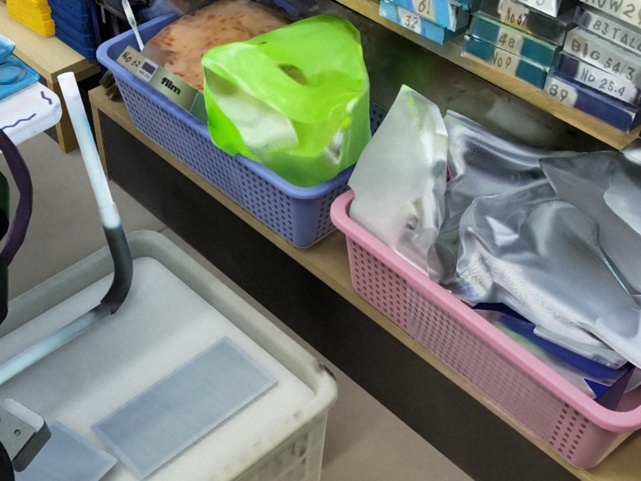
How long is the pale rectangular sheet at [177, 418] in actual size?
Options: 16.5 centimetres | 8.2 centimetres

16.5 centimetres

